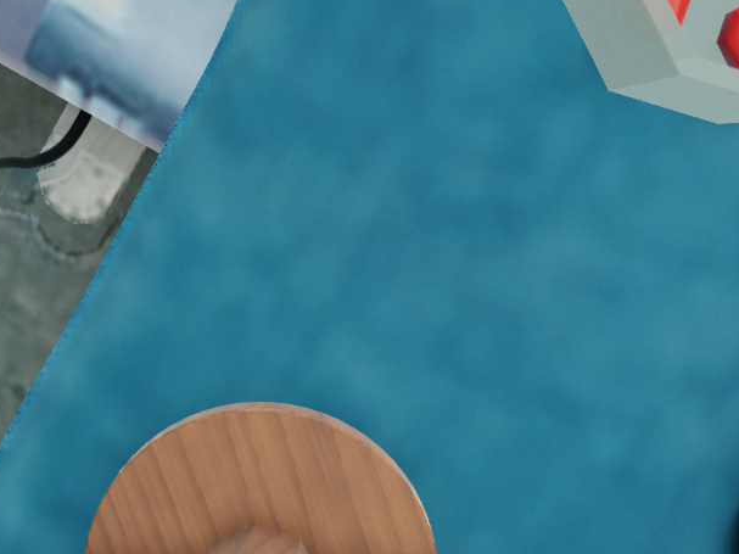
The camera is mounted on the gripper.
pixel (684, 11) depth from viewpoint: 20.6 centimetres.
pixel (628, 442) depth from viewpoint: 22.5 centimetres.
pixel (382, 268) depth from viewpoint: 22.2 centimetres.
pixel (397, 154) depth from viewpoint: 22.0 centimetres.
